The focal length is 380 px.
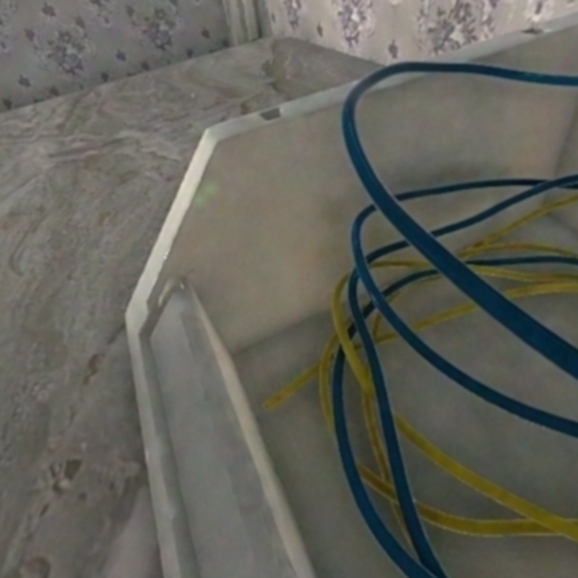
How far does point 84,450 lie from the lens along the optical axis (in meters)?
0.13

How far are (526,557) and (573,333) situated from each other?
0.07 m

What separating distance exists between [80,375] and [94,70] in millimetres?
436

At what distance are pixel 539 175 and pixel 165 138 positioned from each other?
0.23 metres

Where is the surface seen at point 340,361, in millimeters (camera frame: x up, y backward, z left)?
(-14, -97, -12)

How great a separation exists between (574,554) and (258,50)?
45.3cm

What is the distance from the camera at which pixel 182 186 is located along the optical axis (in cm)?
9.6

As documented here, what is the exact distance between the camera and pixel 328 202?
0.363 feet

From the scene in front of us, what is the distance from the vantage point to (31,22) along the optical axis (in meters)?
0.34

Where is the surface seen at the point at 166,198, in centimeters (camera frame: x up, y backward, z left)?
(5.7, -20.9, 7.2)

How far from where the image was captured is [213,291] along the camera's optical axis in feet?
0.38

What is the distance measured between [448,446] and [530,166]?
0.10 m

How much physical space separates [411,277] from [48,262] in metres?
0.17

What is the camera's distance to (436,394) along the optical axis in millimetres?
123

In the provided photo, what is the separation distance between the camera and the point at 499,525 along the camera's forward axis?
0.08 m

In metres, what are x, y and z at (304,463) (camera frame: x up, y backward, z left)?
(-0.043, -0.116, -0.003)

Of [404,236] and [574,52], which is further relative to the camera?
[574,52]

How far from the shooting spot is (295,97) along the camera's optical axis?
0.934ft

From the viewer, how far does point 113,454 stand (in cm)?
12.4
